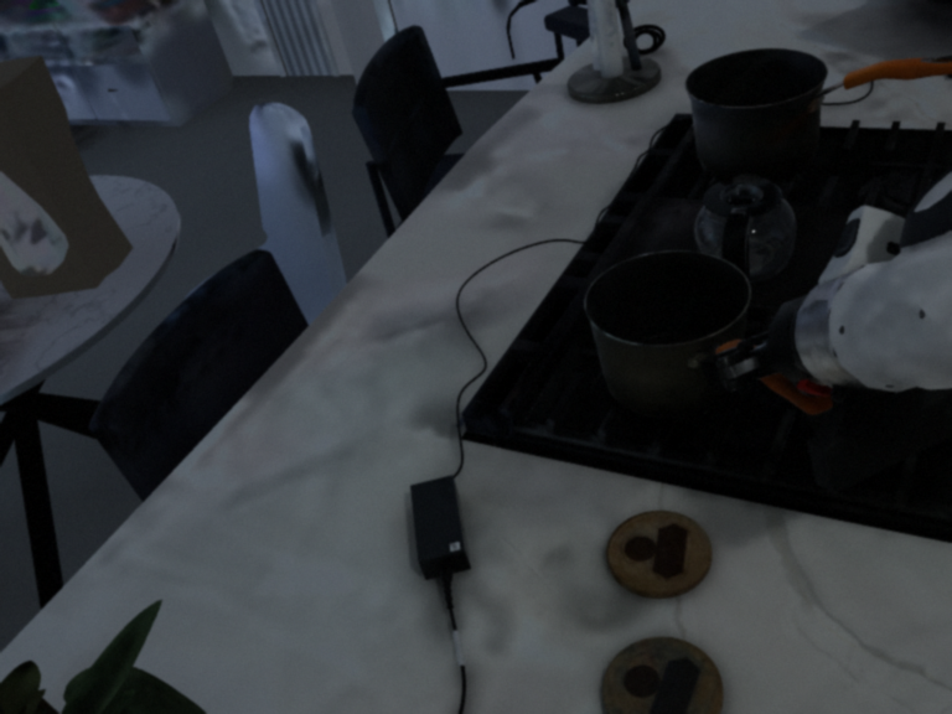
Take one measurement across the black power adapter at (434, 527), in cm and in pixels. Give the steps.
Actual size ≈ 5.0 cm
Edges: (415, 531), (463, 523)
Size in the image = √((463 - 415)² + (531 - 523)²) = 49 px
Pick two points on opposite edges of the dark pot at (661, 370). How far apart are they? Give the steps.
Actual size ≈ 15.2 cm
Edges: (594, 334), (744, 334)
Size in the image = 744 - 594 = 150 px
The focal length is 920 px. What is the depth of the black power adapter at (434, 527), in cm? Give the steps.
Distance = focal length × actual size / size in the image = 920 × 5.0 / 49 = 93.9 cm
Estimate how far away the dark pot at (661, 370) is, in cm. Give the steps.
Distance = focal length × actual size / size in the image = 920 × 15.2 / 150 = 93.2 cm
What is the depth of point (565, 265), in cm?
130.9
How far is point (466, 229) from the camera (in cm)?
144.9
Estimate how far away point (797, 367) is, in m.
0.687
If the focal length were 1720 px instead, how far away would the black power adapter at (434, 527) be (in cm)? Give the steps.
Distance = focal length × actual size / size in the image = 1720 × 5.0 / 49 = 175.5 cm
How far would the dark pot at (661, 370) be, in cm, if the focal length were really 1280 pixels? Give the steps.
Distance = focal length × actual size / size in the image = 1280 × 15.2 / 150 = 129.7 cm
